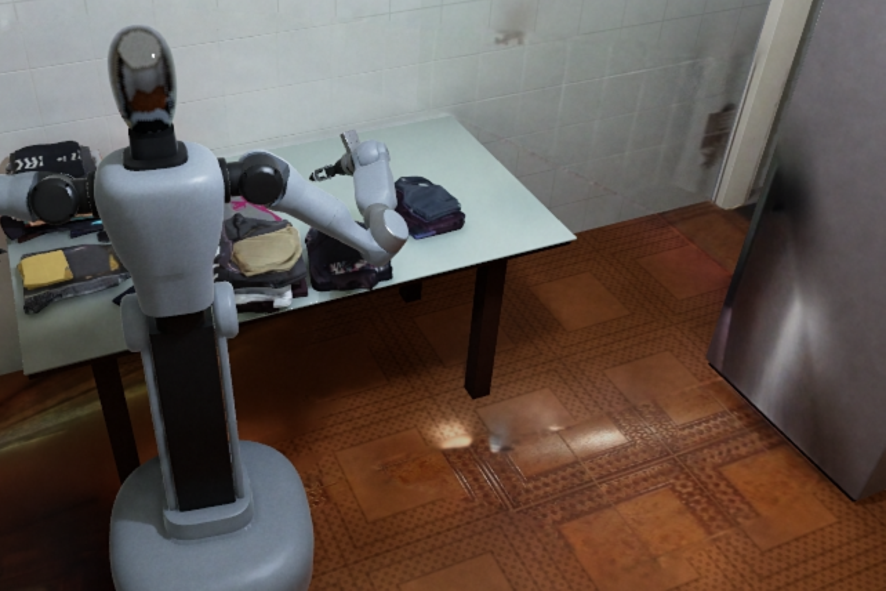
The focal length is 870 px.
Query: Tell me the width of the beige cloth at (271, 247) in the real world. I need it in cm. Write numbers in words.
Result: Twenty centimetres
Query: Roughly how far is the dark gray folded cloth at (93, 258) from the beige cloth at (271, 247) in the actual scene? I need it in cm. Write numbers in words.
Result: Fifty-six centimetres
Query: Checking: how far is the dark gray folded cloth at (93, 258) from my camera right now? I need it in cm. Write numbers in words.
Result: Two hundred fifty-seven centimetres
